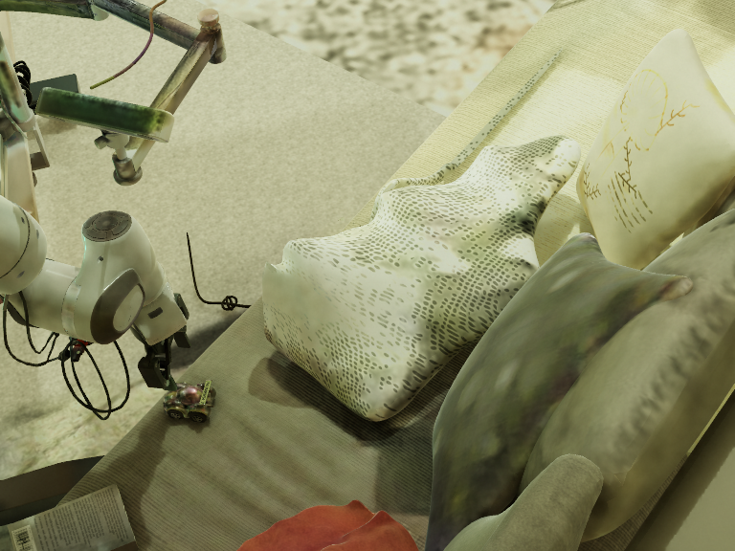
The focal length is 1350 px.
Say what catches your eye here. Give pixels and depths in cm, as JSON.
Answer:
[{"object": "toy car", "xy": [180, 407], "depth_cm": 215.1}, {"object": "cream decorated pillow", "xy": [677, 158], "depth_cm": 208.0}, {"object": "speckled pillow", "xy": [402, 281], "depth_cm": 215.2}]

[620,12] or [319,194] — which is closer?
[620,12]

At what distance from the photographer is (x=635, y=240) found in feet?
7.253

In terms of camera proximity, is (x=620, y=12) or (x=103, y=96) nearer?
(x=620, y=12)

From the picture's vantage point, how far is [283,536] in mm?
1924

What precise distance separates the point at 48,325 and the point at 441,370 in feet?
2.194

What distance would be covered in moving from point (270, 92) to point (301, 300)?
1.232 meters

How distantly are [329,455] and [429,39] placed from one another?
1.506 m

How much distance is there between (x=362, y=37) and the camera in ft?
10.990

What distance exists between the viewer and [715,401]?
1.737 metres

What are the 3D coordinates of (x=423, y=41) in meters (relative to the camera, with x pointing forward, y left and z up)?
(3.325, -0.138, 0.577)

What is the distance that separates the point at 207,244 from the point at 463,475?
48.93 inches

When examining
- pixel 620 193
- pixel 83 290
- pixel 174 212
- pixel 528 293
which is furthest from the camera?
pixel 174 212

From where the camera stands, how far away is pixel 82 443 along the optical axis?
8.678ft

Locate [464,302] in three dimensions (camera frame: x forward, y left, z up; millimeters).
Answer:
(2170, -156, -44)

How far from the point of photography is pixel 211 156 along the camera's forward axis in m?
3.116

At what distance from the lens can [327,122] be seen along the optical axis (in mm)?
3157

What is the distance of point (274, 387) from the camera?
2.198 metres
